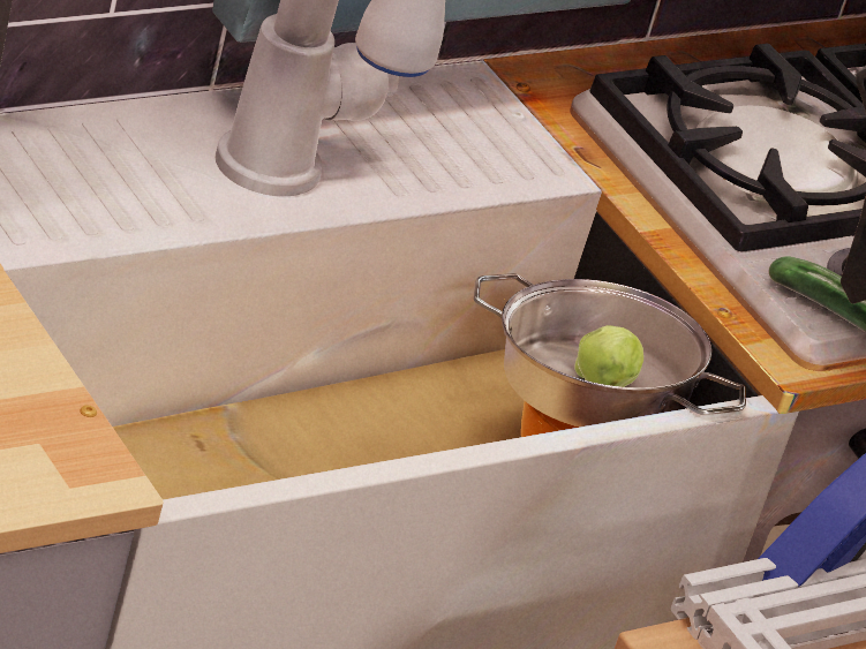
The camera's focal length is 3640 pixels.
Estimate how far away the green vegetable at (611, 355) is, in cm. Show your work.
Real size ~ 3.0 cm
Edge pixels: (579, 348), (643, 362)
Apparent size = sqrt((643 - 579)**2 + (362 - 348)**2) = 66 px
Distance from the camera = focal length * real size / apparent size = 3640 * 3.0 / 66 = 165.5 cm
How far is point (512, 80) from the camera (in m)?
1.820
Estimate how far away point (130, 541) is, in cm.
150.4
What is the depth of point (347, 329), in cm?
173.0
